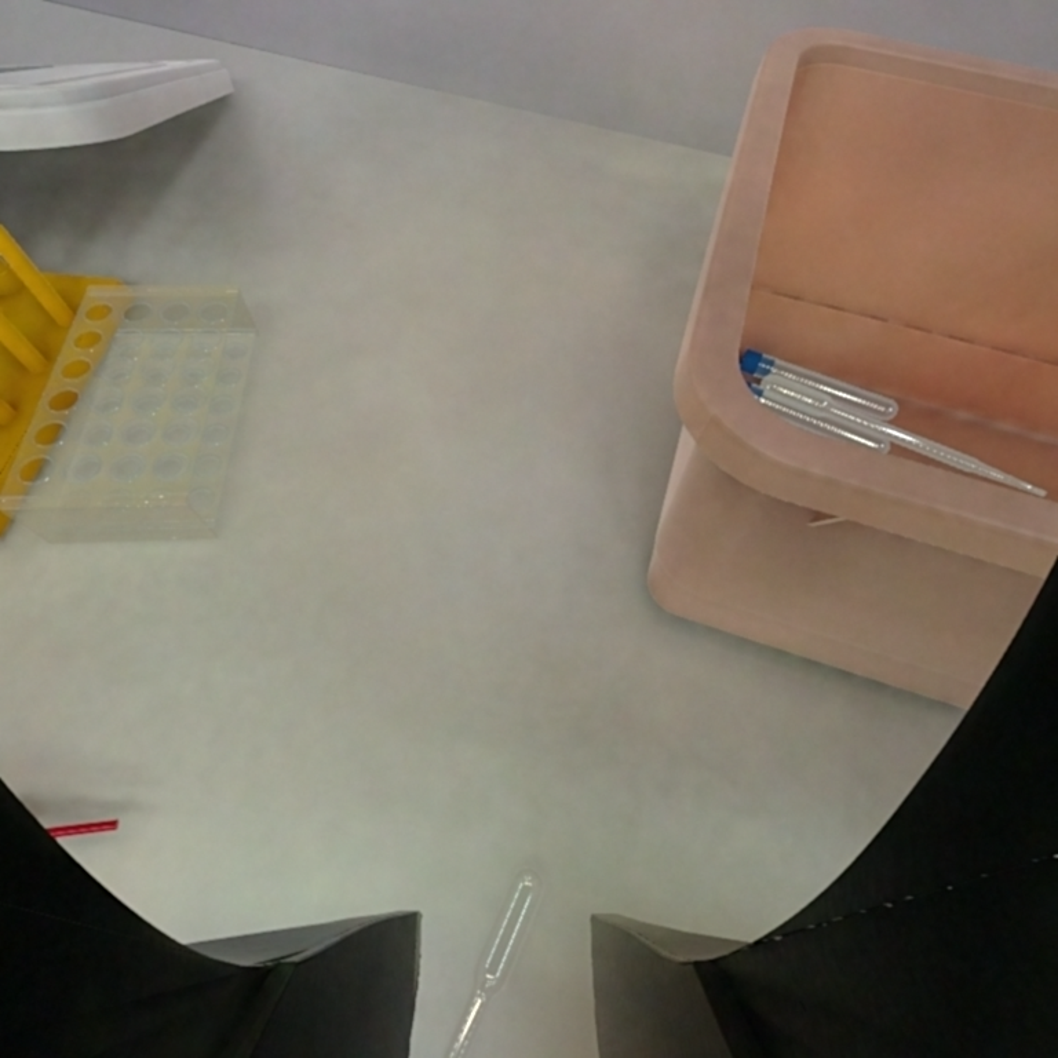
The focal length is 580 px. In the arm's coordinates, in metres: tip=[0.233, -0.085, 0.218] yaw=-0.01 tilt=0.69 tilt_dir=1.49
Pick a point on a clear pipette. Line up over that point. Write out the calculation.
Clear pipette: pixel (504, 936)
Where the gripper would land: (499, 868)
Offset right in the picture ≈ 0.002 m
Offset up in the picture ≈ -0.019 m
Picture right, in the arm's axes = (cos(yaw), sin(yaw)) = (cos(-0.01), sin(-0.01)) = (1.000, -0.010)
Picture up, in the arm's axes = (-sin(yaw), cos(yaw)) = (0.010, 1.000)
Move = offset right × picture right + offset up × picture up = 0.002 × (1.000, -0.010) + (-0.019) × (0.010, 1.000) = (0.002, -0.019) m
New position = tip + move = (0.233, -0.085) + (0.002, -0.019) = (0.235, -0.104) m
Length of the move = √(0.002² + (-0.019)²) = 0.019 m
Lined up before the move (within 0.02 m)? 0.019 < 0.02, so yes
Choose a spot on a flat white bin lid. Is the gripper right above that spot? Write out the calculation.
Flat white bin lid: pixel (70, 113)
Where the gripper would land: (499, 868)
Offset right in the picture ≈ -0.170 m
Offset up in the picture ≈ 0.254 m
Picture right, in the arm's axes = (cos(yaw), sin(yaw)) = (cos(-0.01), sin(-0.01)) = (1.000, -0.010)
Picture up, in the arm's axes = (-sin(yaw), cos(yaw)) = (0.010, 1.000)
Move = offset right × picture right + offset up × picture up = -0.170 × (1.000, -0.010) + 0.254 × (0.010, 1.000) = (-0.167, 0.256) m
New position = tip + move = (0.233, -0.085) + (-0.167, 0.256) = (0.066, 0.171) m
Length of the move = √((-0.167)² + 0.256²) = 0.306 m
Lined up (within 0.02 m)? 0.306 ≥ 0.02, so no
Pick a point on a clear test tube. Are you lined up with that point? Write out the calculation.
Clear test tube: pixel (880, 409)
Where the gripper would land: (499, 868)
Offset right in the picture ≈ 0.198 m
Offset up in the picture ≈ 0.209 m
Picture right, in the arm's axes = (cos(yaw), sin(yaw)) = (cos(-0.01), sin(-0.01)) = (1.000, -0.010)
Picture up, in the arm's axes = (-sin(yaw), cos(yaw)) = (0.010, 1.000)
Move = offset right × picture right + offset up × picture up = 0.198 × (1.000, -0.010) + 0.209 × (0.010, 1.000) = (0.200, 0.207) m
New position = tip + move = (0.233, -0.085) + (0.200, 0.207) = (0.433, 0.122) m
Length of the move = √(0.200² + 0.207²) = 0.288 m
Lined up (within 0.02 m)? 0.288 ≥ 0.02, so no
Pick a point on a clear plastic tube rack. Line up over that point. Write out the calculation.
Clear plastic tube rack: pixel (153, 321)
Where the gripper would land: (499, 868)
Offset right in the picture ≈ -0.173 m
Offset up in the picture ≈ 0.232 m
Picture right, in the arm's axes = (cos(yaw), sin(yaw)) = (cos(-0.01), sin(-0.01)) = (1.000, -0.010)
Picture up, in the arm's axes = (-sin(yaw), cos(yaw)) = (0.010, 1.000)
Move = offset right × picture right + offset up × picture up = -0.173 × (1.000, -0.010) + 0.232 × (0.010, 1.000) = (-0.171, 0.234) m
New position = tip + move = (0.233, -0.085) + (-0.171, 0.234) = (0.062, 0.149) m
Length of the move = √((-0.171)² + 0.234²) = 0.290 m
Lined up before the move (within 0.02 m)? 0.290 ≥ 0.02, so no
